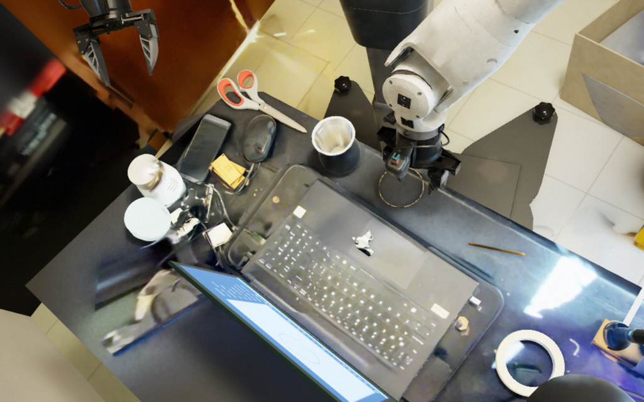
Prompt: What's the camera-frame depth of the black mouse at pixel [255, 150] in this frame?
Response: 1.128 m

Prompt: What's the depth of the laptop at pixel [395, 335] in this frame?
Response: 0.937 m

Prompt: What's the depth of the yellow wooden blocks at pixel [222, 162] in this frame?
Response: 1.155 m

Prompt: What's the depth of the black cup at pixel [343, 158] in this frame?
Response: 1.040 m

